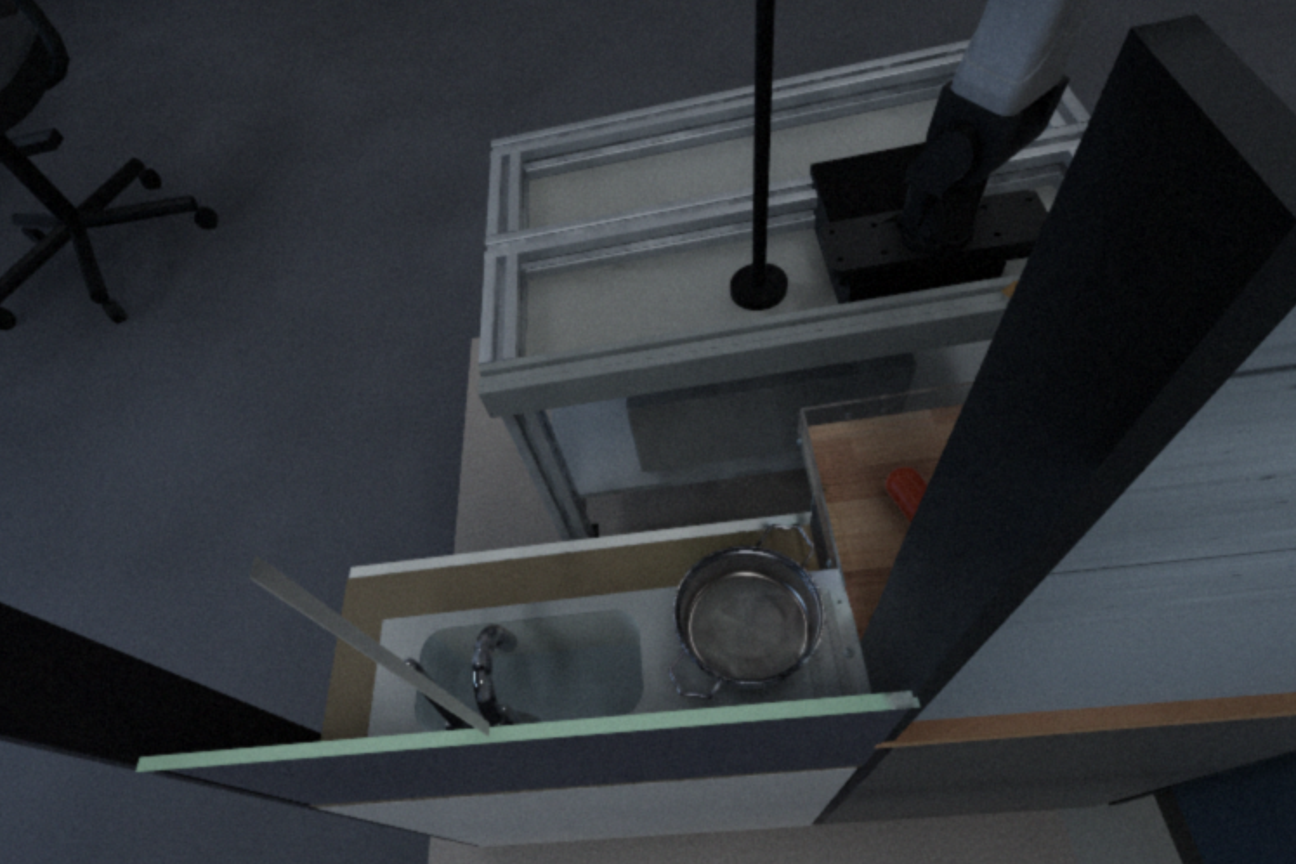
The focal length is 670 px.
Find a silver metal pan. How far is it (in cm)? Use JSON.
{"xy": [722, 608], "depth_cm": 47.7}
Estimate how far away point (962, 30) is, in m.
1.67
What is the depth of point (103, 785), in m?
1.08
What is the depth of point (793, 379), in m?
0.82
